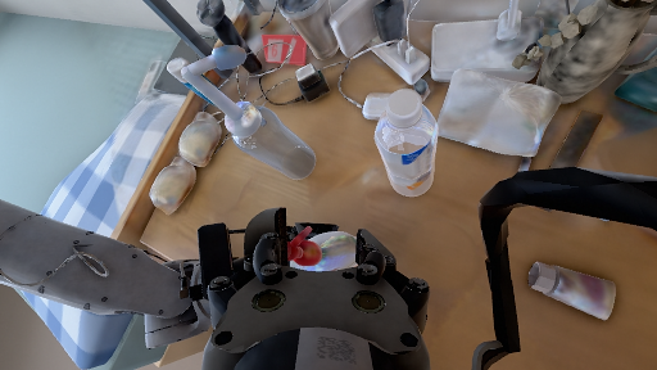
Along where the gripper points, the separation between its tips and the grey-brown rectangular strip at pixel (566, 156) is 156 millimeters.
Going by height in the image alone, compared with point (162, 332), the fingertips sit higher.
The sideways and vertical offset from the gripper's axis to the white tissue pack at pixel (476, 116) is 198 millimeters to the right and 92 millimeters up.
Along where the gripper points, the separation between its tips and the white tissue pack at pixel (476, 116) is 169 millimeters.
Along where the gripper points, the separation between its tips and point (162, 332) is 89 millimeters.
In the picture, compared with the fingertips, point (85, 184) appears higher.
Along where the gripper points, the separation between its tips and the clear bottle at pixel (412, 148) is 53 millimeters.
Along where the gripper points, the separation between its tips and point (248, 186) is 293 millimeters.
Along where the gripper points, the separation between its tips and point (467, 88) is 179 millimeters.
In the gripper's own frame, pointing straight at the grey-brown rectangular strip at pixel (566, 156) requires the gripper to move up.
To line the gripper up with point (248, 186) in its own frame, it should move 145 millimeters to the left and 35 millimeters down.
